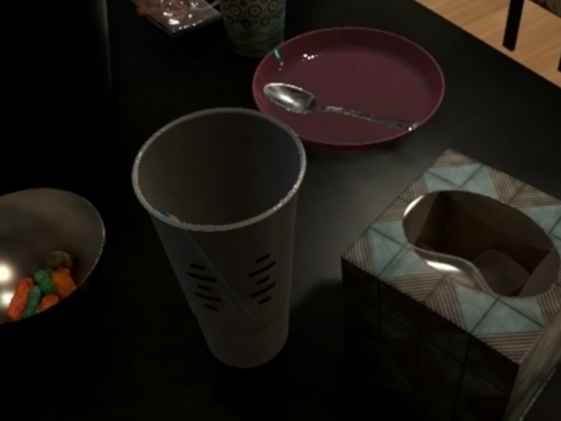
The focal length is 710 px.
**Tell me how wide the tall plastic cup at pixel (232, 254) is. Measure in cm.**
8.3 cm

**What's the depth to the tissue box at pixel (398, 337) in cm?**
40.8 cm

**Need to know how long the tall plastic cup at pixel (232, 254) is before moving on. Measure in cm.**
15.3 cm

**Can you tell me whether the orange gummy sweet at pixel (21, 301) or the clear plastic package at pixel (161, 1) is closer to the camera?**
the orange gummy sweet

